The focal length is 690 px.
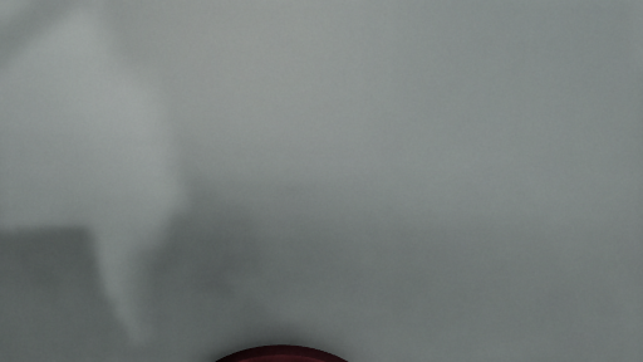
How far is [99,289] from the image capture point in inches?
4.14

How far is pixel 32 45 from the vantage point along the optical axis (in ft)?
0.301

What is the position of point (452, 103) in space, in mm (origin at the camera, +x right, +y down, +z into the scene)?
(18, -11, 96)

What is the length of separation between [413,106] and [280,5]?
2.3cm

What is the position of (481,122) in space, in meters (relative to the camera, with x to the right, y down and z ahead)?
(0.022, -0.008, 0.097)

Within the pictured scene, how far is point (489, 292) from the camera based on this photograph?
10.7 centimetres

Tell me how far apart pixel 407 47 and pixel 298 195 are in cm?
2.6

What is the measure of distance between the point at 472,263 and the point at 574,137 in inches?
0.94

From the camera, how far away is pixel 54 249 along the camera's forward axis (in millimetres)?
103

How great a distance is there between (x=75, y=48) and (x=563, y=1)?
0.065m

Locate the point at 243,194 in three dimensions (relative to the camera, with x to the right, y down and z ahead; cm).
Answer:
(-1.1, 0.2, 10.0)

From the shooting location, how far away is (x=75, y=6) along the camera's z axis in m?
0.090

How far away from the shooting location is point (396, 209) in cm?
10.1

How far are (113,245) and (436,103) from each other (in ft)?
0.169

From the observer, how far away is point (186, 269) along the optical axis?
10.4 centimetres

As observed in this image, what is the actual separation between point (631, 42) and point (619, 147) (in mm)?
15

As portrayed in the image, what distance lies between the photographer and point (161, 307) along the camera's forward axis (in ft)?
0.349

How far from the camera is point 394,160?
98mm
